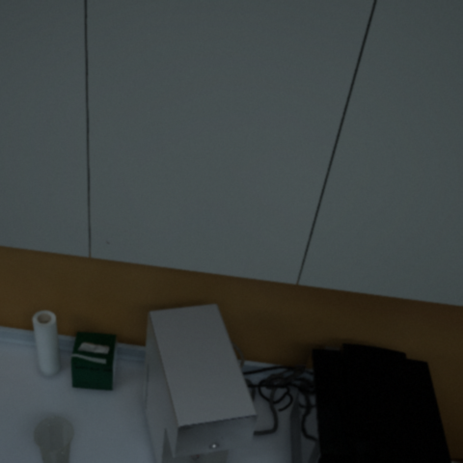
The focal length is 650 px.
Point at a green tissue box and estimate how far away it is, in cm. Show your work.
Position in the image: (101, 366)
Opposite edges: (90, 388), (95, 332)
Apparent size = √((95 − 90)² + (388 − 332)²) = 56 px
True size ≈ 15.8 cm
Depth = focal length × true size / apparent size = 650 × 15.8 / 56 = 183.4 cm
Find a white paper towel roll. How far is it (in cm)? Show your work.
Position in the image: (48, 329)
Opposite edges: (35, 344), (58, 341)
Apparent size = √((58 − 35)² + (344 − 341)²) = 23 px
True size ≈ 6.5 cm
Depth = focal length × true size / apparent size = 650 × 6.5 / 23 = 183.7 cm
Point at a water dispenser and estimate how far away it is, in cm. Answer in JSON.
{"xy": [203, 380], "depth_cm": 142.7}
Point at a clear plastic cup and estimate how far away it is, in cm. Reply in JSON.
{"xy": [58, 444], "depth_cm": 168.1}
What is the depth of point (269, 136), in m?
1.055
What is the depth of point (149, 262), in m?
1.272
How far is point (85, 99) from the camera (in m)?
1.058
